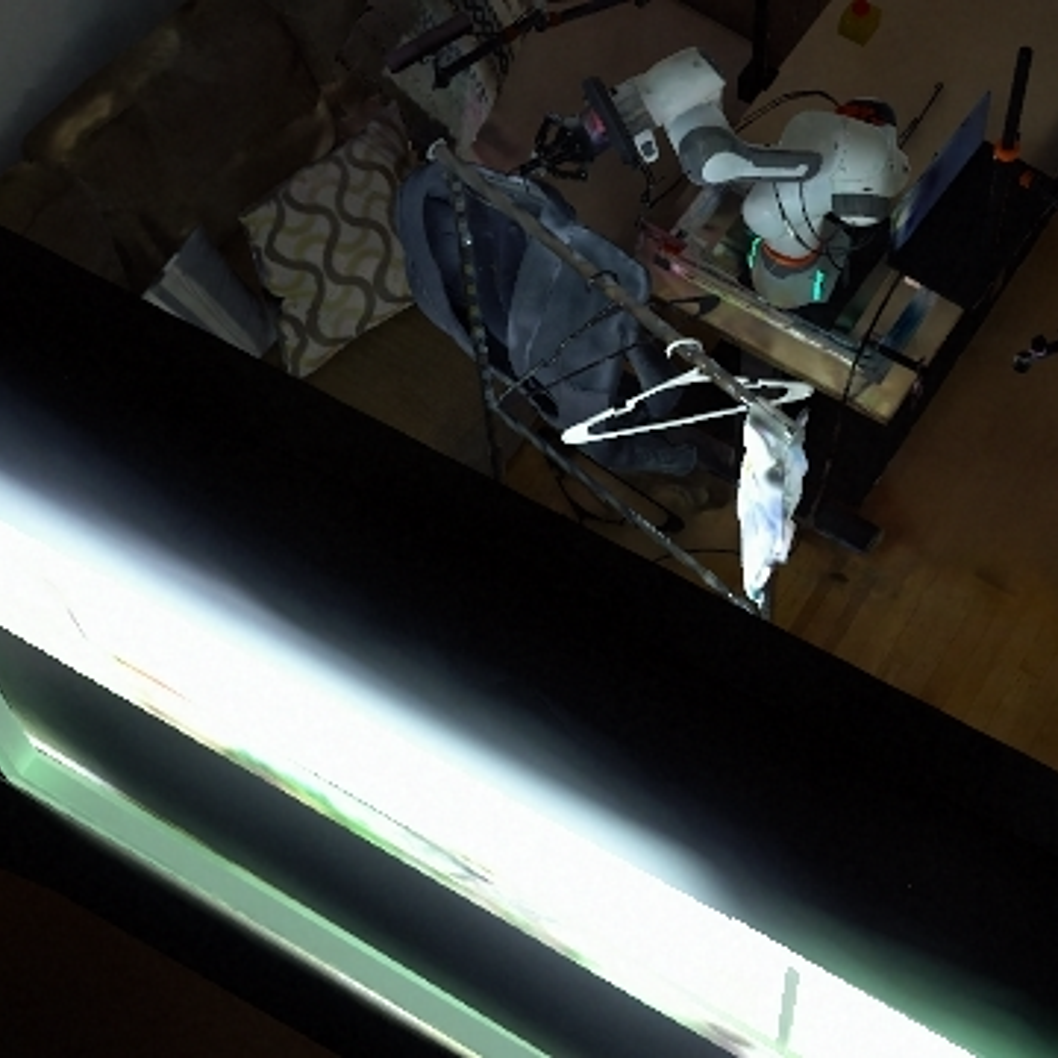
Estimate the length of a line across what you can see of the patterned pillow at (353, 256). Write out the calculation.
Physical span ≈ 35.0 cm
Opposite edges: (297, 171), (392, 314)
Span in pixels = sqrt((392 - 297)^2 + (314 - 171)^2) = 172 px
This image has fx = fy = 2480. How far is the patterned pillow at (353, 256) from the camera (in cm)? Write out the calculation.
Depth = focal length * physical span / span in pixels = 2480 * 35.0 / 172 = 504.7 cm
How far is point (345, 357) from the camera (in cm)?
516.5
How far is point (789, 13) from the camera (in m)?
5.636
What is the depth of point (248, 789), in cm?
387.3
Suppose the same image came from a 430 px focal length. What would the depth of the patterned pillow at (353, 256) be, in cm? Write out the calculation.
Depth = focal length * physical span / span in pixels = 430 * 35.0 / 172 = 87.5 cm
